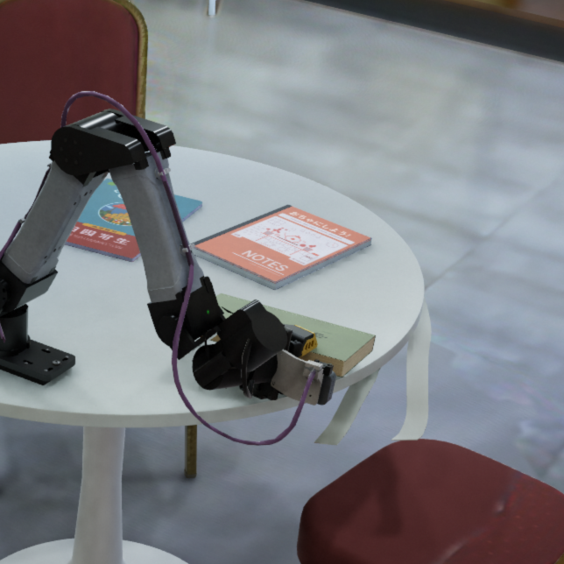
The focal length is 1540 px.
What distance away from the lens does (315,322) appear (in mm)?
2199

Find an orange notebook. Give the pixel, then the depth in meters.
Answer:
(282, 253), 2.508 meters

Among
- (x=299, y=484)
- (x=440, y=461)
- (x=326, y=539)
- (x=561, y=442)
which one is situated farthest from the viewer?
(x=561, y=442)

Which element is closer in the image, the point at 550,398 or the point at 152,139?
the point at 152,139

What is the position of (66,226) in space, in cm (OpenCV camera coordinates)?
(-27.9, -7.2, 200.3)

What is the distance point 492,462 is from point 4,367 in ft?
2.961

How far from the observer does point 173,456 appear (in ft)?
10.910

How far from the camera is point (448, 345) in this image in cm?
391.9

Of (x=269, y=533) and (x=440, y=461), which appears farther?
(x=269, y=533)

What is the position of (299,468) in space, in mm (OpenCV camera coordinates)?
(39, 402, 3332)

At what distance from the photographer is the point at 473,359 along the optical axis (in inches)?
152.07

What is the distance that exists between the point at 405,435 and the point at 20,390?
59.3 cm

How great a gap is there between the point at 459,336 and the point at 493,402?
1.087ft

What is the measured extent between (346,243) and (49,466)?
1009 millimetres

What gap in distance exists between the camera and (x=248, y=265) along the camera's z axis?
2455 millimetres

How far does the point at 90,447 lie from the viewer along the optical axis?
2618 millimetres

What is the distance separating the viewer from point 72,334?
2.231 meters

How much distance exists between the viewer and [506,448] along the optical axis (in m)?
3.488
